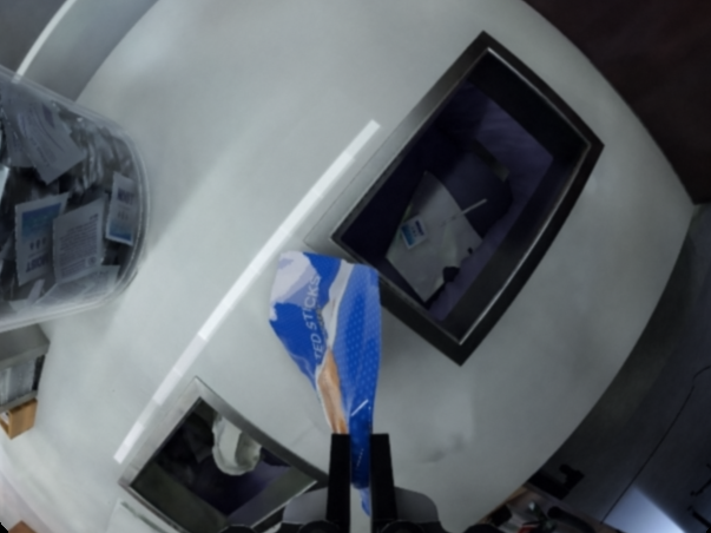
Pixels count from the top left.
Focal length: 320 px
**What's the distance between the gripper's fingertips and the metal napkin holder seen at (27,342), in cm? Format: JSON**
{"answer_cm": 44.6}

